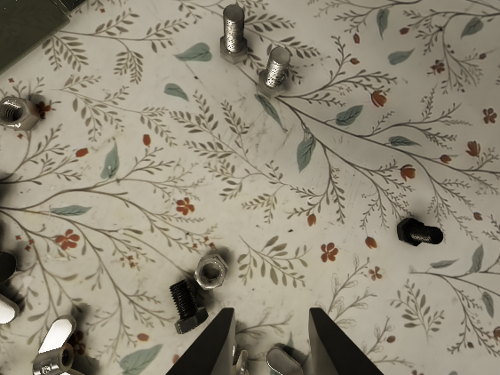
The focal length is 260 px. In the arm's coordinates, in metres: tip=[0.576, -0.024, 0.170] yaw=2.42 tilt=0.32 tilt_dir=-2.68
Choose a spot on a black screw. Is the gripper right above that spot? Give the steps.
Black screw: pixel (179, 294)
Going straight down, the gripper lands at: (249, 252)
Gap right in the image ≈ -0.052 m
Gap up in the image ≈ -0.026 m
Image right, in the arm's axes = (cos(yaw), sin(yaw)) = (cos(2.42), sin(2.42)) = (-0.751, 0.661)
Image up, in the arm's axes = (-sin(yaw), cos(yaw)) = (-0.661, -0.751)
Move = gap right · image right + gap up · image up = -0.052 · (-0.751, 0.661) + (-0.026) · (-0.661, -0.751) = (0.056, -0.015) m
New position = tip + move = (0.576, -0.024) + (0.056, -0.015) = (0.632, -0.039) m
Length of the move = √(0.056² + (-0.015)²) = 0.058 m
Lined up (within 0.02 m)? 0.058 ≥ 0.02, so no
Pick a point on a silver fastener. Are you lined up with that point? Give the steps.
Silver fastener: pixel (53, 371)
Going straight down, the gripper lands at: (249, 252)
Gap right in the image ≈ -0.131 m
Gap up in the image ≈ -0.070 m
Image right, in the arm's axes = (cos(yaw), sin(yaw)) = (cos(2.42), sin(2.42)) = (-0.751, 0.661)
Image up, in the arm's axes = (-sin(yaw), cos(yaw)) = (-0.661, -0.751)
Move = gap right · image right + gap up · image up = -0.131 · (-0.751, 0.661) + (-0.070) · (-0.661, -0.751) = (0.145, -0.034) m
New position = tip + move = (0.576, -0.024) + (0.145, -0.034) = (0.721, -0.058) m
Length of the move = √(0.145² + (-0.034)²) = 0.149 m
Lined up (within 0.02 m)? 0.149 ≥ 0.02, so no
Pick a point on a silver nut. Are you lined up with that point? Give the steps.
Silver nut: pixel (204, 261)
Going straight down, the gripper lands at: (249, 252)
Gap right in the image ≈ -0.036 m
Gap up in the image ≈ -0.003 m
Image right, in the arm's axes = (cos(yaw), sin(yaw)) = (cos(2.42), sin(2.42)) = (-0.751, 0.661)
Image up, in the arm's axes = (-sin(yaw), cos(yaw)) = (-0.661, -0.751)
Move = gap right · image right + gap up · image up = -0.036 · (-0.751, 0.661) + (-0.003) · (-0.661, -0.751) = (0.029, -0.022) m
New position = tip + move = (0.576, -0.024) + (0.029, -0.022) = (0.605, -0.046) m
Length of the move = √(0.029² + (-0.022)²) = 0.036 m
Lined up (within 0.02 m)? 0.036 ≥ 0.02, so no
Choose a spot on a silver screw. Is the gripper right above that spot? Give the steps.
Silver screw: pixel (229, 49)
Going straight down, the gripper lands at: (249, 252)
Gap right in the image ≈ -0.019 m
Gap up in the image ≈ 0.170 m
Image right, in the arm's axes = (cos(yaw), sin(yaw)) = (cos(2.42), sin(2.42)) = (-0.751, 0.661)
Image up, in the arm's axes = (-sin(yaw), cos(yaw)) = (-0.661, -0.751)
Move = gap right · image right + gap up · image up = -0.019 · (-0.751, 0.661) + 0.170 · (-0.661, -0.751) = (-0.098, -0.140) m
New position = tip + move = (0.576, -0.024) + (-0.098, -0.140) = (0.478, -0.164) m
Length of the move = √((-0.098)² + (-0.140)²) = 0.171 m
Lined up (within 0.02 m)? 0.171 ≥ 0.02, so no
